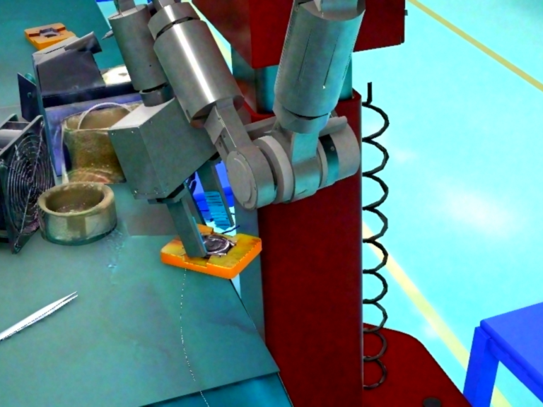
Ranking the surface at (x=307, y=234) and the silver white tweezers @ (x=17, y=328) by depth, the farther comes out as the surface at (x=307, y=234).
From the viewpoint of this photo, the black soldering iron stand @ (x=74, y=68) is 4.3 feet away.
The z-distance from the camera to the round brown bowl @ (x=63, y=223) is 3.8 feet.
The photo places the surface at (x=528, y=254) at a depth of 8.1 feet.
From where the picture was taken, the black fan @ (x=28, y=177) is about 3.9 feet away.
